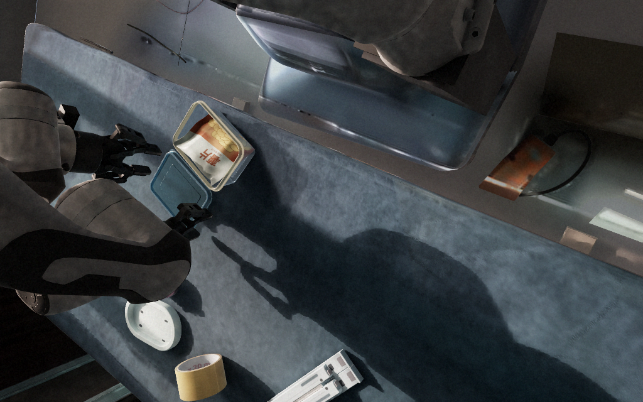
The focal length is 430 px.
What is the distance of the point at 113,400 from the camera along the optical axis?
108.3 cm

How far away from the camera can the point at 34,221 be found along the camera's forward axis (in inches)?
13.85

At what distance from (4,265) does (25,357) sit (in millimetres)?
1318

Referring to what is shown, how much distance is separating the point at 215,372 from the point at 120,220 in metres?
0.42

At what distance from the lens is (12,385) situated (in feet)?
4.40

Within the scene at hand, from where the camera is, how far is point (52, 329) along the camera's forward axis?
1.43m

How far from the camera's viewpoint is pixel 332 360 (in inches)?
28.75

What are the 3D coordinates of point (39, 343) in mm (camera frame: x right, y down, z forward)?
(-919, 465, 1398)

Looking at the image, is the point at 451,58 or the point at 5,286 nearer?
the point at 5,286

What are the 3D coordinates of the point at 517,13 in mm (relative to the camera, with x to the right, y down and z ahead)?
(434, -416, 952)

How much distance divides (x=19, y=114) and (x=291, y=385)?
608mm

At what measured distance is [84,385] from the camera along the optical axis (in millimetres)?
1231

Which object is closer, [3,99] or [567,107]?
[3,99]

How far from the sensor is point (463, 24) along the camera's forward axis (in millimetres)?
560

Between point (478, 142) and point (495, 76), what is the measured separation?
0.900 ft

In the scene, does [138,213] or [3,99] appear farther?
[3,99]

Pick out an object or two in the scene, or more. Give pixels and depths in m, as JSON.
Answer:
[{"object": "clear plastic food box", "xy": [243, 151], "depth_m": 0.728}, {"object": "orange box", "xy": [524, 169], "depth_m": 1.193}, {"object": "white folded stand", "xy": [340, 373], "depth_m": 0.725}, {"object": "yellow tape roll", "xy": [201, 383], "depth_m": 0.793}, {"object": "dark rectangular panel", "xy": [611, 78], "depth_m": 1.114}, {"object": "white oval tray", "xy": [152, 321], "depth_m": 0.945}]

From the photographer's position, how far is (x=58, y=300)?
517 millimetres
